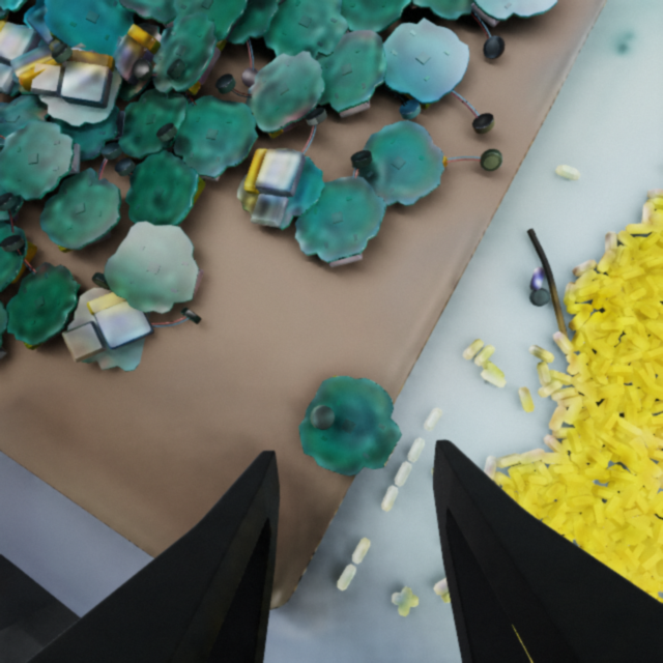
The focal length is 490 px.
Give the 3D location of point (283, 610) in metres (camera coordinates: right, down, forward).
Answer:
(-0.015, 0.087, 0.151)

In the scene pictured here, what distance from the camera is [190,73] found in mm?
142

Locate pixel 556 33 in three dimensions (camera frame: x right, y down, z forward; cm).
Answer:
(6.7, -8.9, 14.5)

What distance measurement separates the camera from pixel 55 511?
165 mm

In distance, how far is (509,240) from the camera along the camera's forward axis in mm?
163

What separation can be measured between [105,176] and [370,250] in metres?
0.089

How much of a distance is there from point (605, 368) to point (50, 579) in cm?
19.0

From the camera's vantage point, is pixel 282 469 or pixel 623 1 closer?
pixel 282 469

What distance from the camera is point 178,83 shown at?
14.3 cm

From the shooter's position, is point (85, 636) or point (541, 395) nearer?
point (85, 636)

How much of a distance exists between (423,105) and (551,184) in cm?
5.6

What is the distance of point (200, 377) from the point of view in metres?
0.139

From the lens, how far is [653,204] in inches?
6.14

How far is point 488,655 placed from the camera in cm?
8.5

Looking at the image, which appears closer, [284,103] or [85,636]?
[85,636]

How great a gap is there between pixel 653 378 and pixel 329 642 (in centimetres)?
12.5

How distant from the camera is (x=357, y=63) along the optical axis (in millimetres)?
143

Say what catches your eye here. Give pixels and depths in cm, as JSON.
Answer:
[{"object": "circuit board", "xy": [358, 411], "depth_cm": 12.5}, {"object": "pale green scalloped disc", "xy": [163, 264], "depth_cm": 13.8}, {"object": "pale blue scalloped disc", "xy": [428, 74], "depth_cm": 14.1}]
